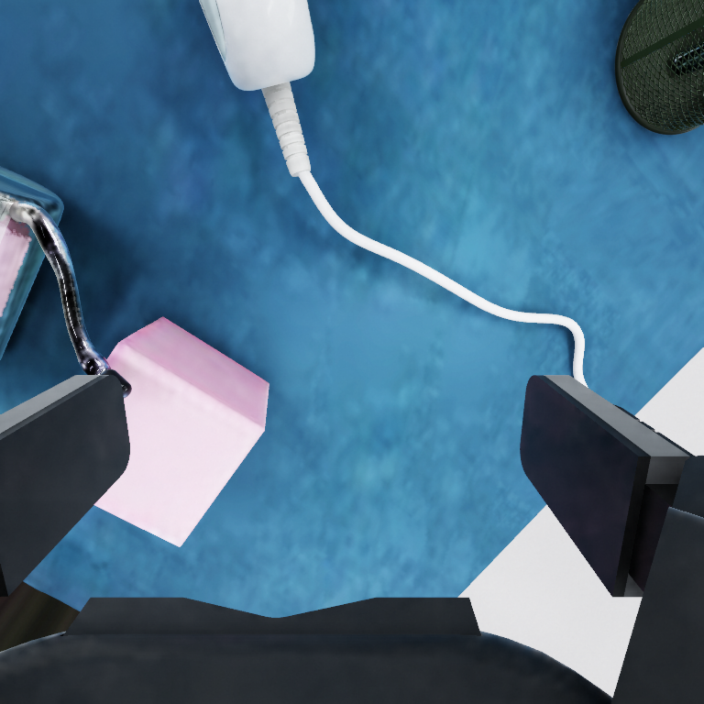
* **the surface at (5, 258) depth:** 185 mm.
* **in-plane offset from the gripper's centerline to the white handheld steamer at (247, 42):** Left: 30 mm, up: 100 mm.
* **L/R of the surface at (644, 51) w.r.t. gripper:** Right.
